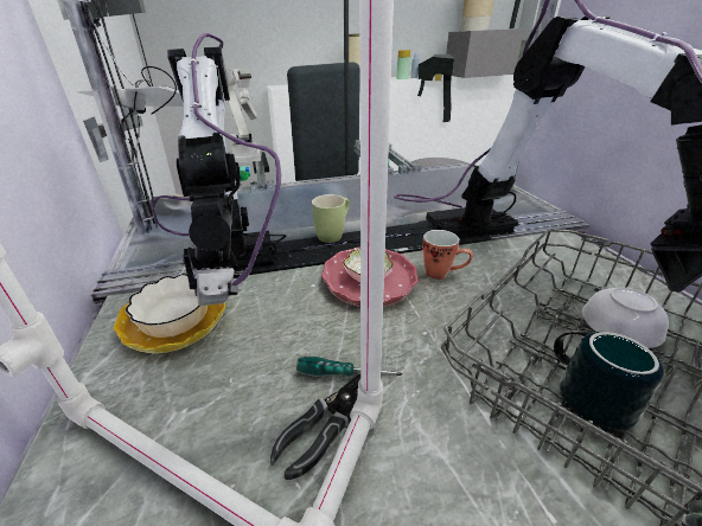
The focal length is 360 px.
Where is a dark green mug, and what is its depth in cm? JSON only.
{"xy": [613, 377], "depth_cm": 41.9}
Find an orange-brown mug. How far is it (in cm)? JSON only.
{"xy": [435, 241], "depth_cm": 76.7}
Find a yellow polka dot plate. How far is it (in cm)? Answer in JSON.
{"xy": [145, 342], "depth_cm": 61.3}
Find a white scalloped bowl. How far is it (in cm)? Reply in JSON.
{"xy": [160, 318], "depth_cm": 65.5}
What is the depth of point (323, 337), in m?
0.623
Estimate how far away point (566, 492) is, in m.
0.401
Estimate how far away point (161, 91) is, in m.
0.828
